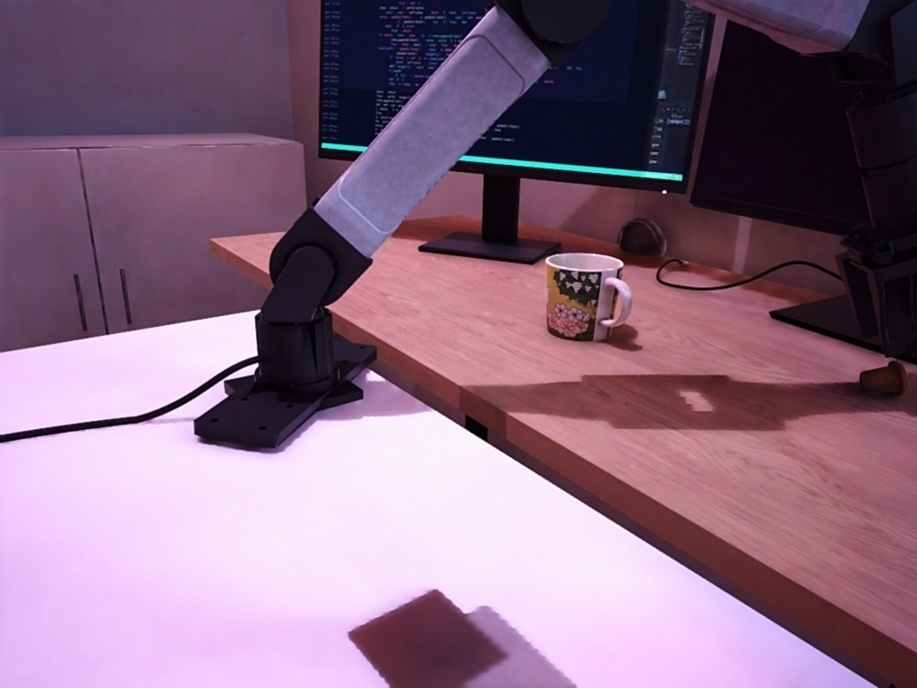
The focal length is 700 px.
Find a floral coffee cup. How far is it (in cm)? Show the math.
Pixel: (594, 277)
Edges: (545, 297), (632, 297)
Size in the image = 632 - 545 = 87 px
True size ≈ 9.4 cm
Distance = focal length × true size / size in the image = 700 × 9.4 / 87 = 75.6 cm
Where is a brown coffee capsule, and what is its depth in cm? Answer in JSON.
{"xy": [897, 384], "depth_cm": 60.9}
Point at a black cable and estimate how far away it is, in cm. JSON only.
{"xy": [683, 263], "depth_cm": 107.9}
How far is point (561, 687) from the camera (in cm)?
30.8
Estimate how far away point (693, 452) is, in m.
0.51
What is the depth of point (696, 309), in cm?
86.1
